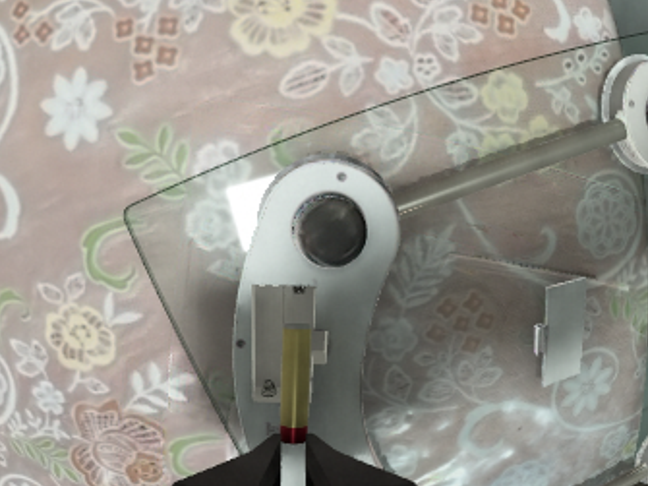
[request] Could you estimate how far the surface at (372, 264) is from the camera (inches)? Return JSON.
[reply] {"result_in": 6.7}
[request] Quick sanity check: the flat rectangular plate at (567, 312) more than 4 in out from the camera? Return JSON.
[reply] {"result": true}
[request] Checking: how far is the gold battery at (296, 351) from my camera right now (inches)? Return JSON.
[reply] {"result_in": 6.3}
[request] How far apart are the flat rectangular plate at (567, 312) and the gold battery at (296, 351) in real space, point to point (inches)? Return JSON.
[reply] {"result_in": 4.8}
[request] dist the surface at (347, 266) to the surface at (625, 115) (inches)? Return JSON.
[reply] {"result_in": 5.2}
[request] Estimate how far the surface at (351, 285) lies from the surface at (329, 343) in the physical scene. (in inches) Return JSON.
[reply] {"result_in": 0.9}
